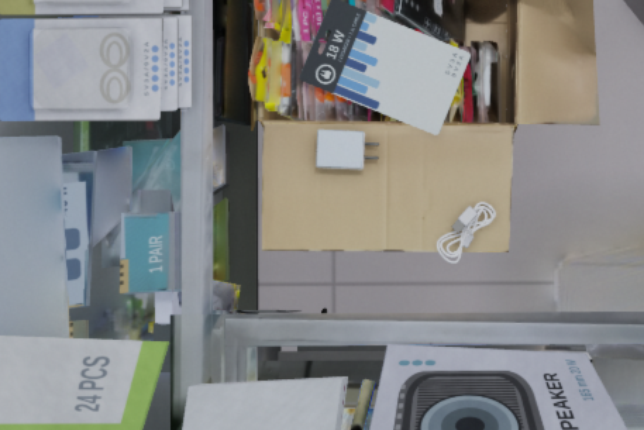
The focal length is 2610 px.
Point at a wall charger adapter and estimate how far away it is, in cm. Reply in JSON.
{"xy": [343, 152], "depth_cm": 317.2}
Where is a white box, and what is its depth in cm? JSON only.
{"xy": [247, 403], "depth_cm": 291.8}
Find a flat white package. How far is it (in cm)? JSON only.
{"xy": [71, 68], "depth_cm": 304.1}
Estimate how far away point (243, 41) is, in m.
3.327
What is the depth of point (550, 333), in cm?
303.4
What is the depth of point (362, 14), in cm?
319.6
